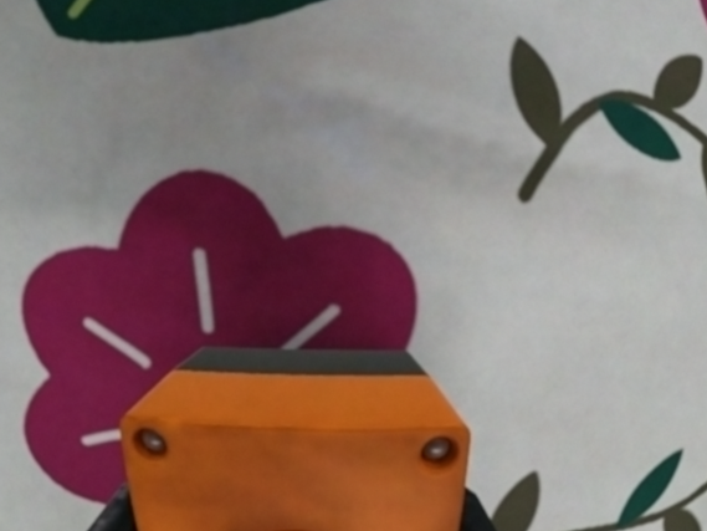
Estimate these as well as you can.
Question: Work out how far the orange button box near (342, 500) is from the camera's viewpoint. Report lengths in cm.
Answer: 8.5

Question: How far away does the point at (271, 490) sit from the point where this was shot in cm?
Answer: 8.4

Question: Estimate depth: the point at (505, 393). Report lengths in cm.
Answer: 18.1

Question: What distance separates the point at (264, 112) from the camera in cm?
Answer: 17.4

Question: Is the point at (72, 379) less than 30cm from the camera? Write 1 for yes and 0 for no.
Answer: 1

